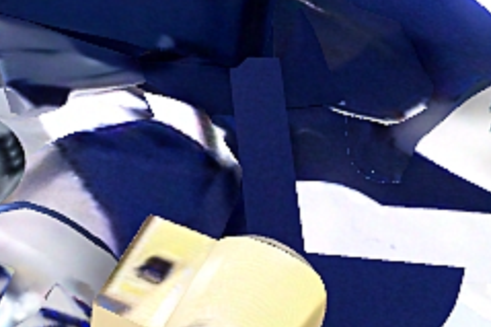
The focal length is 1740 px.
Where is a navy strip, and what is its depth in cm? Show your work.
Location: (266, 112)
Opposite edges: (240, 163), (291, 156)
Size in the image = √((291 - 240)² + (163 - 156)²) = 51 px
Actual size ≈ 4.9 cm
Depth = focal length × actual size / size in the image = 1740 × 4.9 / 51 = 167.2 cm
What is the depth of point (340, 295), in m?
1.533
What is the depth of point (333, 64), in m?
1.699
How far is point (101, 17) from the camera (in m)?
1.656
